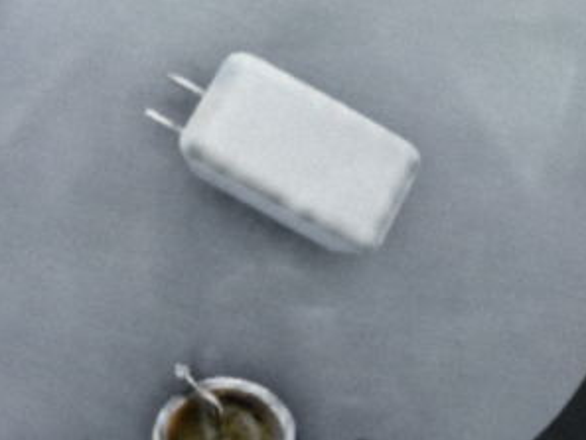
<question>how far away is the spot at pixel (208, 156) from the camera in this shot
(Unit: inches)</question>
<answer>The range from the camera to the spot at pixel (208, 156) is 5.3 in.</answer>
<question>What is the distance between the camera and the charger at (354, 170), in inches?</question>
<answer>The distance from the camera to the charger at (354, 170) is 5.4 in.</answer>
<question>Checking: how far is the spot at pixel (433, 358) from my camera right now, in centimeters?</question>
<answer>Measured from the camera, the spot at pixel (433, 358) is 19.3 cm away.</answer>
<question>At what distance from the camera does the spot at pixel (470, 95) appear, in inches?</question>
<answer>The spot at pixel (470, 95) lies at roughly 7.8 in from the camera.</answer>
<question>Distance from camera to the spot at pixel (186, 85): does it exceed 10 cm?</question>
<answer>yes</answer>
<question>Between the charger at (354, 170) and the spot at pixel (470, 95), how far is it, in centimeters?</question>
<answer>Going straight from the spot at pixel (470, 95) to the charger at (354, 170) covers 8.4 cm.</answer>
